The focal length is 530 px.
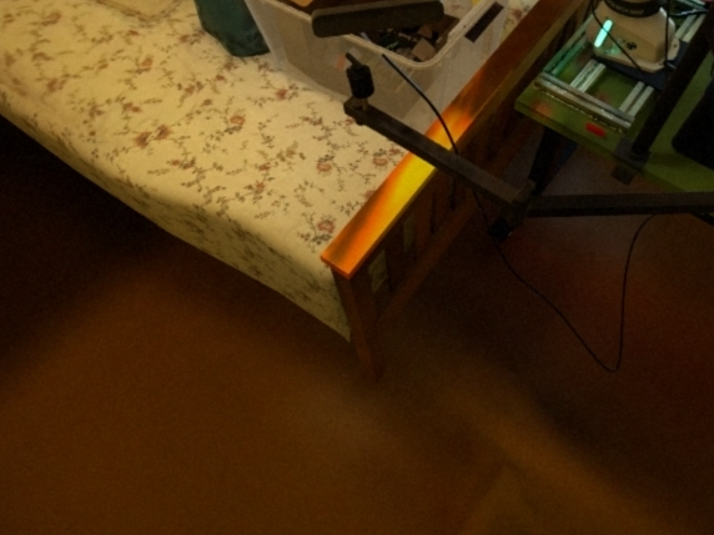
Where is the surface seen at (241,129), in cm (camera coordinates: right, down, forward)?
(-27.0, -33.5, 126.2)

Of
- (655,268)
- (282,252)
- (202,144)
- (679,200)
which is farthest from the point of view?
(655,268)

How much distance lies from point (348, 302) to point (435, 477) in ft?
2.55

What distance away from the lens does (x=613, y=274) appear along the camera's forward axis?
181.7cm

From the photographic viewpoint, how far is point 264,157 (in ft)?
3.99

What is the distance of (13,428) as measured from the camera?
183.4cm

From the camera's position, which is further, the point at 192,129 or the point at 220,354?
the point at 220,354

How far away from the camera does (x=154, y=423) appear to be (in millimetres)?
1790

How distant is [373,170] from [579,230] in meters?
1.07

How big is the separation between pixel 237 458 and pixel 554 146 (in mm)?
1381

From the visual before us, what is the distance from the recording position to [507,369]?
1.73 metres

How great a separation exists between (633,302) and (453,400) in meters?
0.70

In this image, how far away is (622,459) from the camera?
1592mm

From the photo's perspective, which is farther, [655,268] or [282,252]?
[655,268]

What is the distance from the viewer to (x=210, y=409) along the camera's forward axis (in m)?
1.79

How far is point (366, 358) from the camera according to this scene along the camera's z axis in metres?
1.52

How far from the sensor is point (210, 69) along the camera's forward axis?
1327mm

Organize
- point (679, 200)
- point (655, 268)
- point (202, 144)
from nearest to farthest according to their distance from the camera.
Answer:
point (679, 200) < point (202, 144) < point (655, 268)

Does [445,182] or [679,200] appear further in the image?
[445,182]

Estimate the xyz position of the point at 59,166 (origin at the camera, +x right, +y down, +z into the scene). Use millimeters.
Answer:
(-1208, -429, 2256)

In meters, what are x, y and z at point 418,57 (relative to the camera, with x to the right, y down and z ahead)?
(0.143, -0.482, 1.164)

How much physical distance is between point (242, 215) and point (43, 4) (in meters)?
0.97

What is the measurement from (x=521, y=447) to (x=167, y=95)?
1.39m
